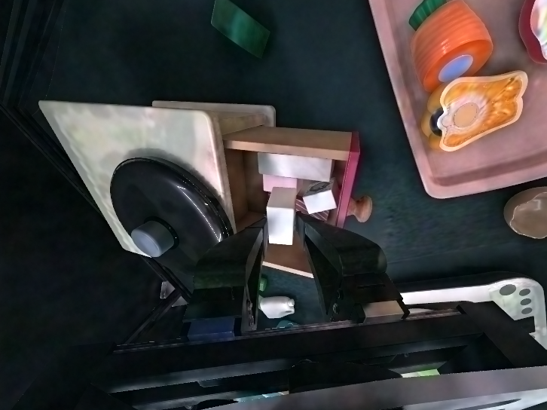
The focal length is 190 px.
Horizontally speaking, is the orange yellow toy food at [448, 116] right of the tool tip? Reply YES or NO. YES
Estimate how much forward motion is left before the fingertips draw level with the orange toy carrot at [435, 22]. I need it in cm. 3.1
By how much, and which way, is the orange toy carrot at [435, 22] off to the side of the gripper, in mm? right by 99
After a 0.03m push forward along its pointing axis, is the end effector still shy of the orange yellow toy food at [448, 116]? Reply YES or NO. NO
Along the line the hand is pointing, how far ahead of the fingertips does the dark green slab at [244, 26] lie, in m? 0.083
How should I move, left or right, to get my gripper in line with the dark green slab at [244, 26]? left
